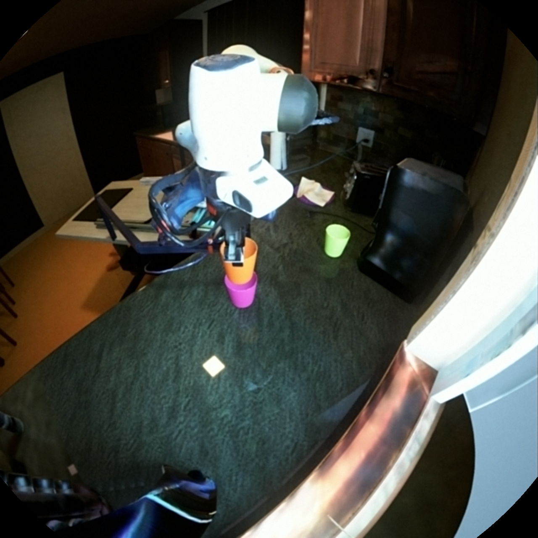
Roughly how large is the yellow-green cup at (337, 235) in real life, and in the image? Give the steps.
Actual size: about 10.4 cm
Endpoints: (335, 257), (339, 224)
Size in pixels = sqrt((339 - 335)^2 + (257 - 224)^2) = 33 px
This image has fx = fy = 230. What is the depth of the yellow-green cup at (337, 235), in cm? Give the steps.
Depth = focal length * actual size / size in pixels = 230 * 10.4 / 33 = 72.5 cm
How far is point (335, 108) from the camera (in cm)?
128.2
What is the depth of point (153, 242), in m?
0.552
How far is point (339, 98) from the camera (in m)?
1.215
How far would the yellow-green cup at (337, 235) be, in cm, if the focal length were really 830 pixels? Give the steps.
Depth = focal length * actual size / size in pixels = 830 * 10.4 / 33 = 261.6 cm
